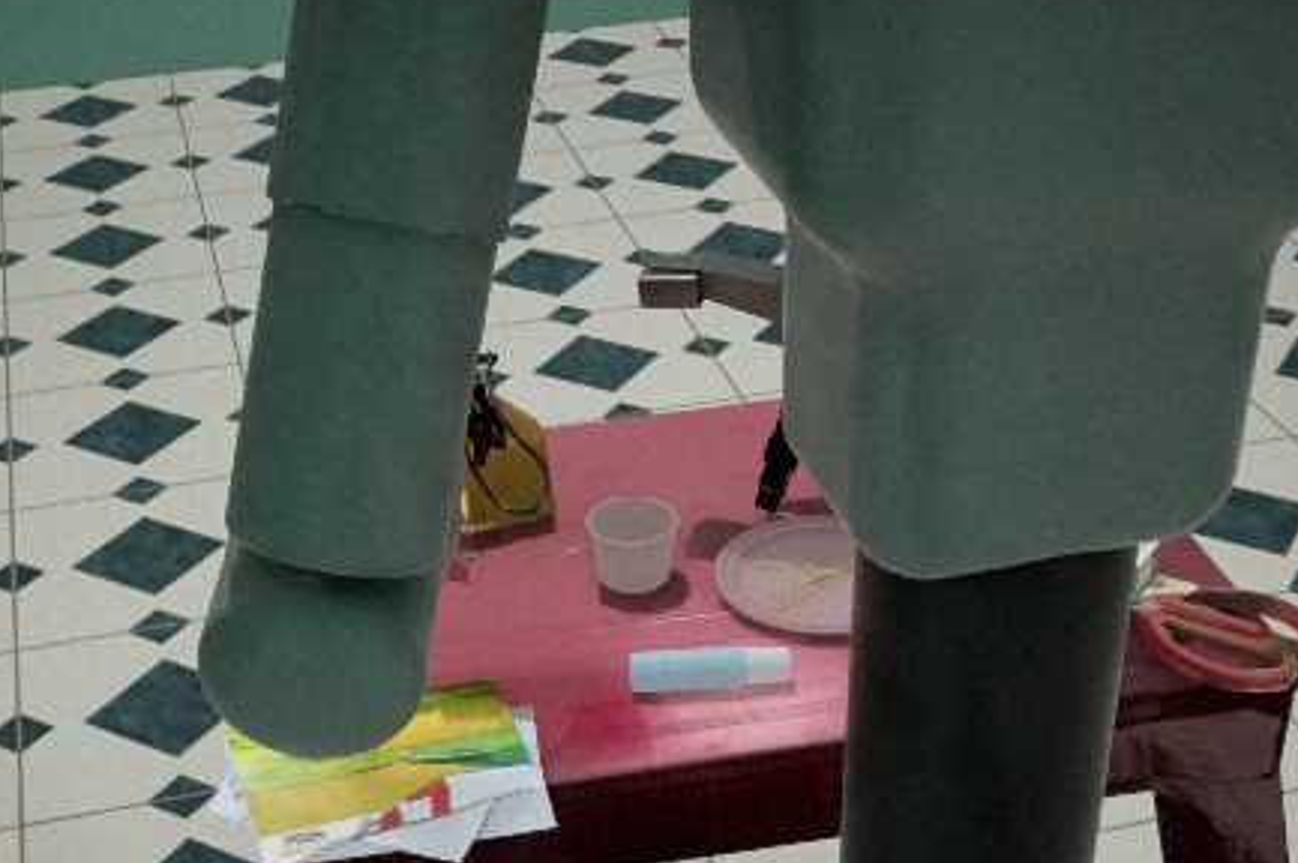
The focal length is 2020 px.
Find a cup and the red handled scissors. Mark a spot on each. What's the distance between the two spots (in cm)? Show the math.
Cup: at (625, 537), depth ≈ 147.5 cm
Red handled scissors: at (1191, 618), depth ≈ 136.9 cm
Gap in the image plane ≈ 38.8 cm
Depth gap = 147.5 − 136.9 = 10.6 cm
Total distance = √(gap in the image plane² + depth gap²) = √(38.8² + 10.6²) = 40.2 cm
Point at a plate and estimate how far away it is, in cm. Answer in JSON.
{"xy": [795, 537], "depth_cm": 149.3}
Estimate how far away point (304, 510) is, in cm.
72.5
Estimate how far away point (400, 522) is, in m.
0.734
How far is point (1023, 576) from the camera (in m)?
0.878
